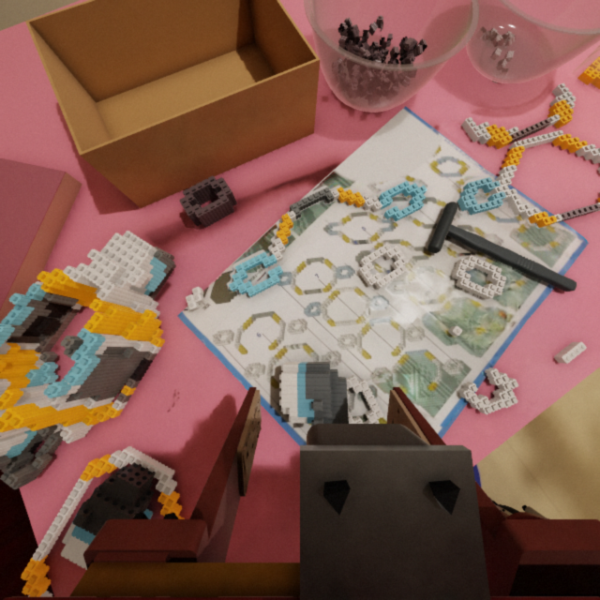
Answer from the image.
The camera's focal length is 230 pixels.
Does the camera see the big multicolour block model at (90, 383) from a shorter distance than the dark grey hammer at (465, 237)? Reply YES or NO.
=> YES
Estimate the camera's range to the surface at (441, 75).
=> 24.3 cm
Find the depth of the surface at (54, 517).
=> 16.2 cm
So which is further, the surface at (101, 452) or the surface at (399, 169)?
=> the surface at (399, 169)
Please tell me the depth of the surface at (277, 459) as seen from the camera.
=> 17.2 cm
I want to know how far the surface at (84, 147) is from the camera.
=> 15.7 cm
Guess how far the surface at (377, 173) is from the lens.
=> 21.8 cm
